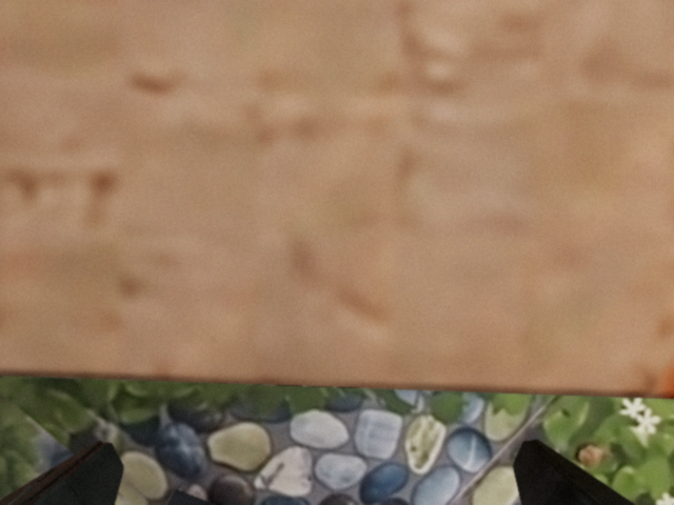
- Which way, and how far, should the hand shift sideways to be centered on the tiny pinkish-beige debris? No need to be exact.
- right by 0.21 meters
- Project the fingertip-to-tiny pinkish-beige debris vector onto the approach axis: how long is it? No need to be exact.
- around 0.17 meters
- With a tolerance of 0.04 meters, is the gripper pointed at the point at (150, 3)? (yes/no)
- no
- The point at (473, 19) - right of the hand or not? (yes/no)
- yes
